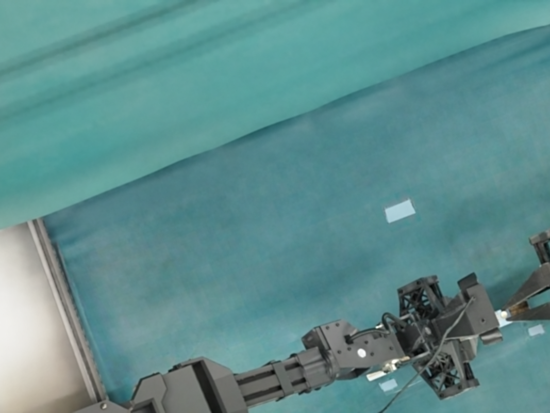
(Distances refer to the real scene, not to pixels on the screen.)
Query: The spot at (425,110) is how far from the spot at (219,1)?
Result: Approx. 0.56 m.
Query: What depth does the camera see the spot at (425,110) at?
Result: Approx. 2.93 m.
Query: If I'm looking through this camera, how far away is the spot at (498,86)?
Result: Approx. 2.93 m.
